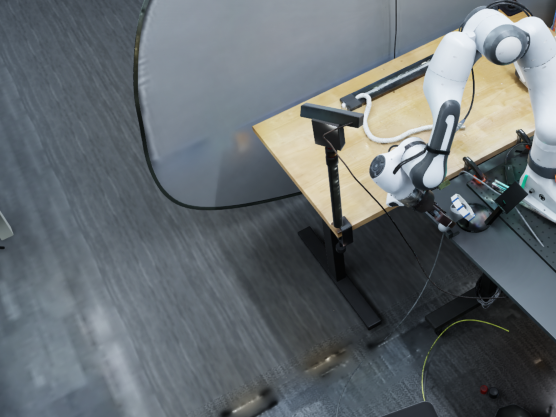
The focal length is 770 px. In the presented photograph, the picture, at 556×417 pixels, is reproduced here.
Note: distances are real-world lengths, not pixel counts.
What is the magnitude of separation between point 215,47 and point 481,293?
4.546 ft

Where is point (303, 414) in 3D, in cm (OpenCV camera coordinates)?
(9.6, 77.4, 288.3)

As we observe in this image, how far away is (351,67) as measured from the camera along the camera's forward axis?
10.265 ft

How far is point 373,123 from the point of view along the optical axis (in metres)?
2.771

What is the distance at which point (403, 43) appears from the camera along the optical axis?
3159 mm

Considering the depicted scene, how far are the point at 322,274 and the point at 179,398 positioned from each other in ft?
2.578

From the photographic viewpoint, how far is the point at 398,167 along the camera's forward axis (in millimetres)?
2141

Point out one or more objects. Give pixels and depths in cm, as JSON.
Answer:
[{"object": "black rail", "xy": [374, 89], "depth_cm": 287.2}, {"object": "white rope", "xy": [422, 128], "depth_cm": 270.5}, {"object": "hand controller", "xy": [458, 207], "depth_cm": 229.8}]

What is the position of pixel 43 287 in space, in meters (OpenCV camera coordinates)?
(-1.040, 0.351, 3.426)

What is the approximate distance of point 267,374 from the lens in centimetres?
300.9

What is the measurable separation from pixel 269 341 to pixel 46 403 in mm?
917

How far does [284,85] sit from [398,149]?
973 mm

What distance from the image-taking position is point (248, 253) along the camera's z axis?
3.397m

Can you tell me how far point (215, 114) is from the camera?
9.815ft

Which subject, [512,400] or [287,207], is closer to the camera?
[512,400]

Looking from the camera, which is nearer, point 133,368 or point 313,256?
point 133,368

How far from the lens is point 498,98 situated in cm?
277.1

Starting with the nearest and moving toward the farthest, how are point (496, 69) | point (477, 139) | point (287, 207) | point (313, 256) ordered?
point (477, 139) → point (496, 69) → point (313, 256) → point (287, 207)
